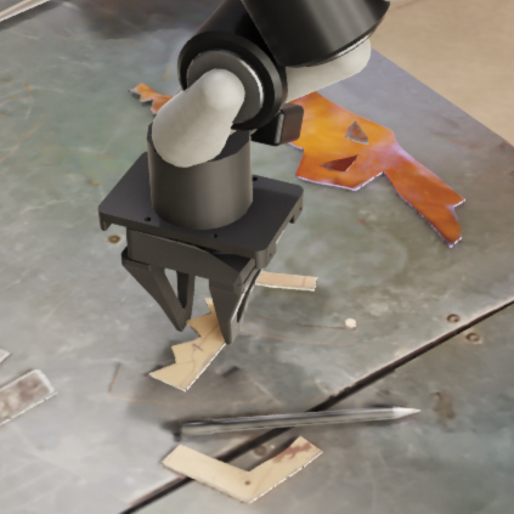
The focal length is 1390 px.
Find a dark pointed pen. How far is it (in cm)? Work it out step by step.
Position in the image: (207, 424)
Opposite edges: (179, 428), (420, 410)
Size in pixels = √((420 - 179)² + (428 - 410)²) = 242 px
Actual size ≈ 14.2 cm
Depth = focal length · actual size / size in pixels = 1390 · 14.2 / 242 = 81.6 cm
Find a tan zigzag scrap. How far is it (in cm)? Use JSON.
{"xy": [186, 370], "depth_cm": 81.8}
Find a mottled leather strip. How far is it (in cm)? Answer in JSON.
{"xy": [40, 387], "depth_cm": 83.5}
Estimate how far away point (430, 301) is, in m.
0.910
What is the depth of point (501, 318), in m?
0.900
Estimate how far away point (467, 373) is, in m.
0.860
